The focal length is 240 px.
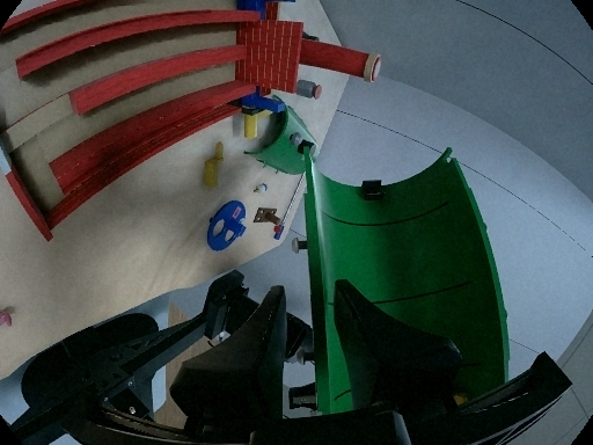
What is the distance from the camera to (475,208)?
5.09 inches

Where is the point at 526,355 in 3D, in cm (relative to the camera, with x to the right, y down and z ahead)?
(86.5, 49.9, 52.0)

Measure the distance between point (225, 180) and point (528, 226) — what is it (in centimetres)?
82.8

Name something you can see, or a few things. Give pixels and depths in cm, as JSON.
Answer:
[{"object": "brown slotted plate", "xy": [263, 218], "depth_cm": 56.5}, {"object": "green curved shell", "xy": [291, 161], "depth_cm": 45.9}, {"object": "octagonal cylinder", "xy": [304, 85], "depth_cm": 41.2}, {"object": "yellow angular block", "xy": [210, 177], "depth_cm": 32.2}]

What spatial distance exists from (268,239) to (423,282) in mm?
535

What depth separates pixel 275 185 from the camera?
552 mm

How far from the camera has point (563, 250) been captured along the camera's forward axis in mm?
440

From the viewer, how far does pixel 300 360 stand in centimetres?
10.5

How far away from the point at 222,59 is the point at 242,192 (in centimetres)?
27.3

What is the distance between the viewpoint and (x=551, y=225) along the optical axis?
0.456 meters

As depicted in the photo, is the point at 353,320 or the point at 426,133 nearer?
the point at 353,320

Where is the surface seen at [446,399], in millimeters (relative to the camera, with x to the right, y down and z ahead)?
(43, 50, 47)

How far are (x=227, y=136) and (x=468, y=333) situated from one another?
14.19 inches

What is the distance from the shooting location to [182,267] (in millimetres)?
369

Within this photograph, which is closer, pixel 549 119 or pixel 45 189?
pixel 45 189

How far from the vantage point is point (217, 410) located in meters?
0.045

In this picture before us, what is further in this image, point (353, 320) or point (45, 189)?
point (45, 189)

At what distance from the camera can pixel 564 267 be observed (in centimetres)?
44.0
